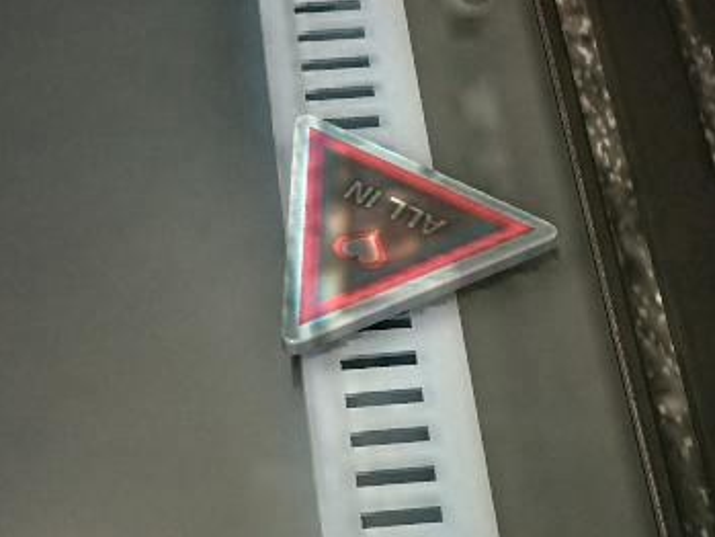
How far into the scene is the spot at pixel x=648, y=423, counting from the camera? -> Around 0.504m.
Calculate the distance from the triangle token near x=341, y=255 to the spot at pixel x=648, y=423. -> Around 0.083m.
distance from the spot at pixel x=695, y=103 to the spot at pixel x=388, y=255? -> Around 0.102m.
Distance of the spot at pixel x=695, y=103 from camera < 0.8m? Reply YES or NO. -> YES.
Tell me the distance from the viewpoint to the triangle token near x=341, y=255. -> Around 0.525m.
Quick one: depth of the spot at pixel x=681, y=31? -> Around 0.593m.
